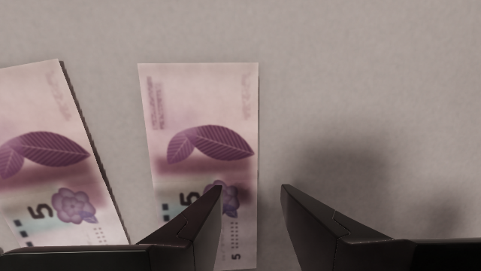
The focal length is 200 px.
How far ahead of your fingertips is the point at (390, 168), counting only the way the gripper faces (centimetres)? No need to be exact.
Close to 2 centimetres.
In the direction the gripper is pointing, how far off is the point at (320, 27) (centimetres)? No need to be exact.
2 centimetres ahead.
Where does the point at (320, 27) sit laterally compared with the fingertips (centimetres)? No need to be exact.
4 centimetres to the right, more or less.
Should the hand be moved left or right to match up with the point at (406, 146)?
That's right.
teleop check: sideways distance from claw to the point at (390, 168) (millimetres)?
92 millimetres to the right, more or less.
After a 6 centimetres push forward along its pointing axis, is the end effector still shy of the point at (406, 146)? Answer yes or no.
no
